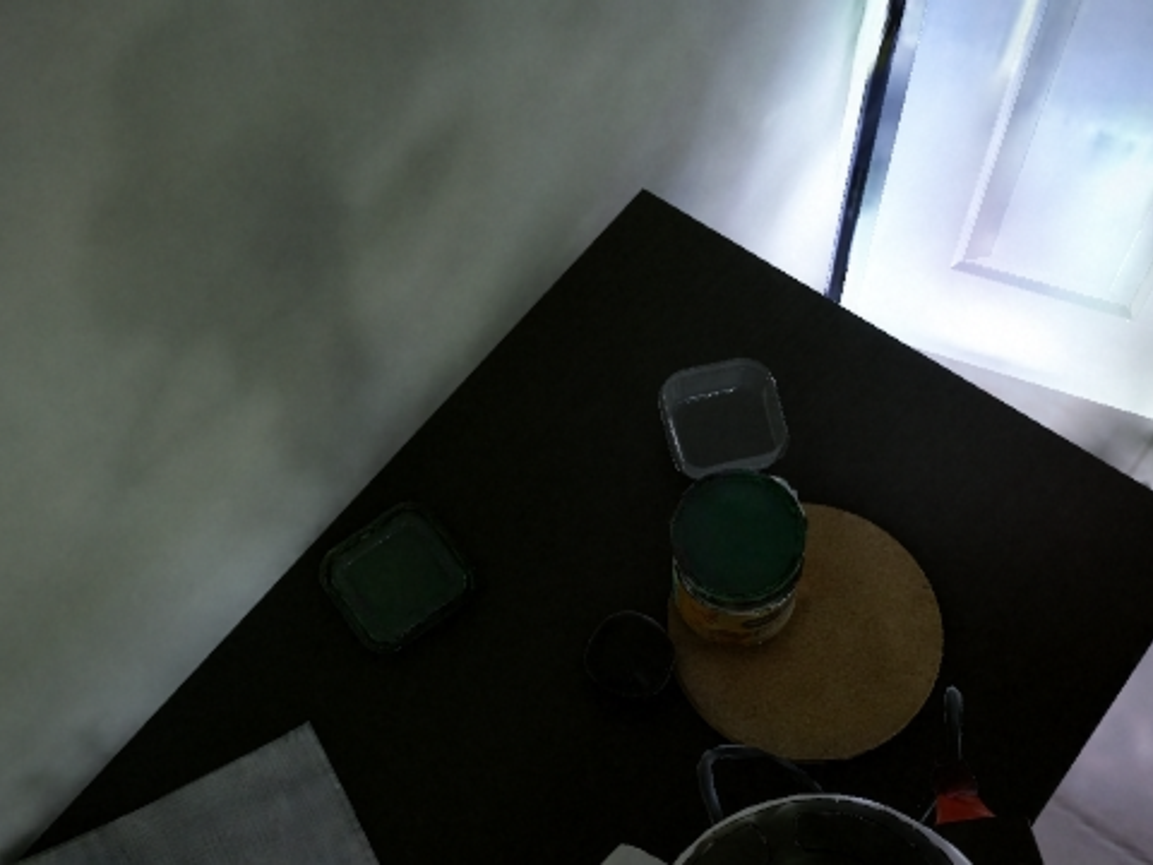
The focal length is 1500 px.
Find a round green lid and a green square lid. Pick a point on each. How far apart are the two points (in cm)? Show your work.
Round green lid: pixel (757, 546), depth ≈ 96.9 cm
Green square lid: pixel (380, 575), depth ≈ 105.6 cm
Gap in the image plane ≈ 25.3 cm
Depth gap = 105.6 − 96.9 = 8.7 cm
Straight-line distance = √(gap in the image plane² + depth gap²) = √(25.3² + 8.7²) = 26.8 cm
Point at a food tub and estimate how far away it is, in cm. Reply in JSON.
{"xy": [731, 633], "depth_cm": 98.6}
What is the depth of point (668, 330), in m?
1.142
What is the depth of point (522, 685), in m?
1.016
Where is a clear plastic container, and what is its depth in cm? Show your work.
Location: (719, 402)
Edge pixels: (665, 432), (780, 405)
Apparent span = √((780 − 665)² + (432 − 405)²) = 118 px
Physical span ≈ 8.8 cm
Depth = focal length × physical span / apparent span = 1500 × 8.8 / 118 = 111.9 cm
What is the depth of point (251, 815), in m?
0.984
